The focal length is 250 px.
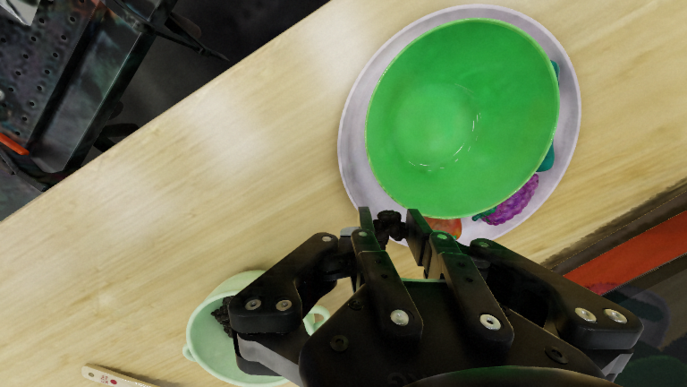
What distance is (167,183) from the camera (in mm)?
286

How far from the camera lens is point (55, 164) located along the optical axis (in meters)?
0.356

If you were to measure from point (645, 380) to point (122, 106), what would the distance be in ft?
3.807

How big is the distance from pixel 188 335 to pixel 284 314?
0.989ft

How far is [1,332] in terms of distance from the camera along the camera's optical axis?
0.358m

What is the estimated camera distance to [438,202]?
0.243 metres

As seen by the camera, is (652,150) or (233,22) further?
(233,22)

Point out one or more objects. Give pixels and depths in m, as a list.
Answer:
- bright green bowl (482,130): 0.257 m

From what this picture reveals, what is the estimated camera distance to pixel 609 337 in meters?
0.075

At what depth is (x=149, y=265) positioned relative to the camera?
1.059ft

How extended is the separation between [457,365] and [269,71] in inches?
10.67

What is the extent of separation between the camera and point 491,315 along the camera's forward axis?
0.239 feet

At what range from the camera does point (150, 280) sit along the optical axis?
0.331m

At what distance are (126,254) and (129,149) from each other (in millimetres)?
142

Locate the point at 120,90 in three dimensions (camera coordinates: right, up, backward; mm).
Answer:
(-310, 142, -341)

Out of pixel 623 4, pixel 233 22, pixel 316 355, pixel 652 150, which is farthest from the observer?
pixel 233 22

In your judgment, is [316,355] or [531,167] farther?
[531,167]

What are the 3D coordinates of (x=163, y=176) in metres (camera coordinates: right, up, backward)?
(-0.208, 0.020, -0.283)
